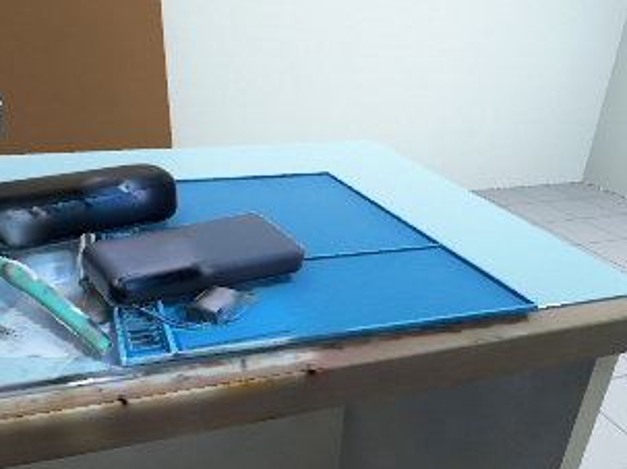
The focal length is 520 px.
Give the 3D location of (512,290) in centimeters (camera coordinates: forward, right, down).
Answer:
(33.3, 12.6, 3.7)

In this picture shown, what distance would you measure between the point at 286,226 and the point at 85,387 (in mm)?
219

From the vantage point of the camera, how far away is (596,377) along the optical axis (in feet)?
1.28

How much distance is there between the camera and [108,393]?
243 mm

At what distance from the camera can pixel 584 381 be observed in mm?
393

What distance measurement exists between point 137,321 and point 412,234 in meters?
0.23

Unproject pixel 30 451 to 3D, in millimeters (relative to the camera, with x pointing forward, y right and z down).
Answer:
(236, -135, 104)

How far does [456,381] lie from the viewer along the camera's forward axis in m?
0.31

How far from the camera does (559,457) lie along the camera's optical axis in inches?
16.62

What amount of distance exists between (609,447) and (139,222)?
1.47 metres

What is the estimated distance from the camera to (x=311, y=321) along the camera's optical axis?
11.56 inches

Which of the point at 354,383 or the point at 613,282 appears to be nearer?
the point at 354,383

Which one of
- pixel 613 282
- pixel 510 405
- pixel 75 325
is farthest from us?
pixel 510 405

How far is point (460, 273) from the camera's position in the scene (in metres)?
0.36

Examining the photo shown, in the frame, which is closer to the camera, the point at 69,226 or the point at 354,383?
the point at 354,383

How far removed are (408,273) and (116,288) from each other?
0.617 ft

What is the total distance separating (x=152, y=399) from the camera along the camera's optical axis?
246mm
